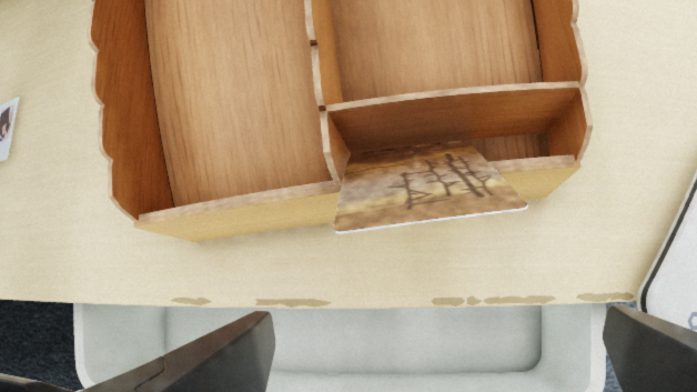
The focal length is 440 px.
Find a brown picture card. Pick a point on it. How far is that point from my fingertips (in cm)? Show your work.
Where the fingertips would meet: pixel (444, 330), depth: about 11.0 cm
Brown picture card: pixel (416, 188), depth: about 14.0 cm
Forward = object depth - fingertip depth = 14.0 - 11.0 = 3.0 cm
Right of the fingertips: about -0.6 cm
Down from the fingertips: about -4.1 cm
Distance = sqrt(forward^2 + right^2 + down^2) = sqrt(3.0^2 + (-0.6)^2 + (-4.1)^2) = 5.1 cm
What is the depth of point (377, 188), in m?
0.145
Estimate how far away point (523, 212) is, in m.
0.216
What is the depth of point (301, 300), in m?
0.220
